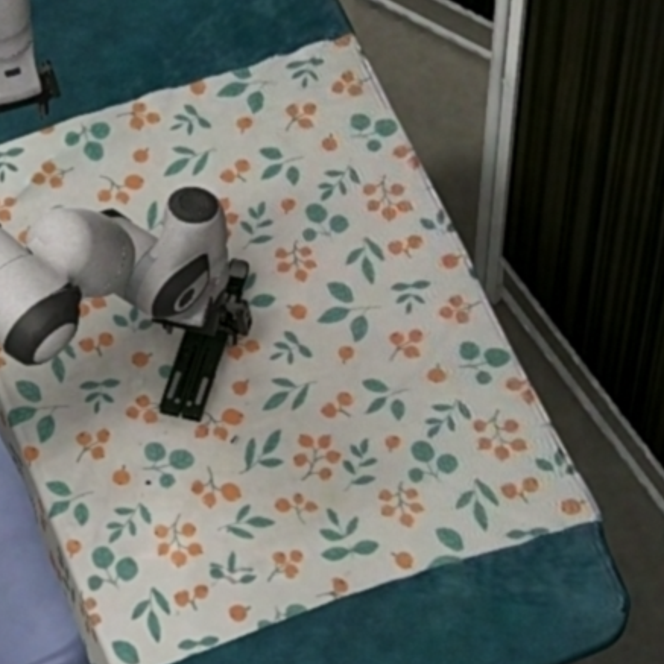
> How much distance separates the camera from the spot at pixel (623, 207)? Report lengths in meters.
4.66 meters.
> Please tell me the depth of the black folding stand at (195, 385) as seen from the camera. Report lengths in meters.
4.41 meters.
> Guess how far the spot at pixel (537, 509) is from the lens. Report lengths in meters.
4.32 meters.
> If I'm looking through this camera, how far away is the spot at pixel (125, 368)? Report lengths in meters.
4.43 meters.
